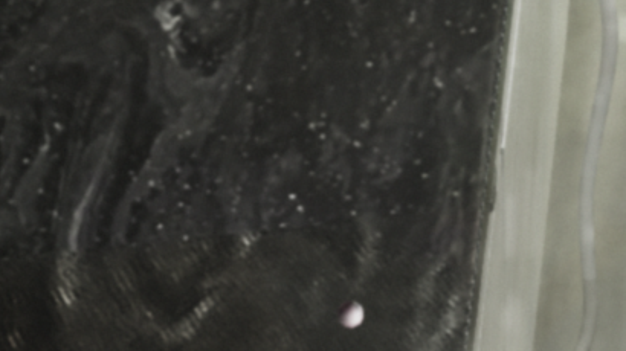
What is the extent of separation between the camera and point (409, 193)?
140.6 centimetres

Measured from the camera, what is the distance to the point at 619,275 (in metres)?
2.34

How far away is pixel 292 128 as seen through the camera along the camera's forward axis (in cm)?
142.3

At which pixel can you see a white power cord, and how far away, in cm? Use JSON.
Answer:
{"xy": [596, 119], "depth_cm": 175.5}

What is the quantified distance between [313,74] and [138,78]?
0.234ft

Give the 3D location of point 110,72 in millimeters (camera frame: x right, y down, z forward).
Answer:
(-82, -42, 1440)

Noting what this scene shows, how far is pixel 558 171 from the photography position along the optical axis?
237.8 cm

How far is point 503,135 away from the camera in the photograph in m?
1.64

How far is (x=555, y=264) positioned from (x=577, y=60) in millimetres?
156

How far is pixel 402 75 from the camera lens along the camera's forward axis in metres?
1.43

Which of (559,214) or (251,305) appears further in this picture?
(559,214)

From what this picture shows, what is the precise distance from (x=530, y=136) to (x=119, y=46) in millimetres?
513

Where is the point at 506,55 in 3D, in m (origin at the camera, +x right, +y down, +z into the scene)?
(0.080, -0.049, 1.467)

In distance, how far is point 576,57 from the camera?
241.9cm

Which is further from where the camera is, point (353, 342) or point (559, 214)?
point (559, 214)

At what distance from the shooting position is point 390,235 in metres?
1.40
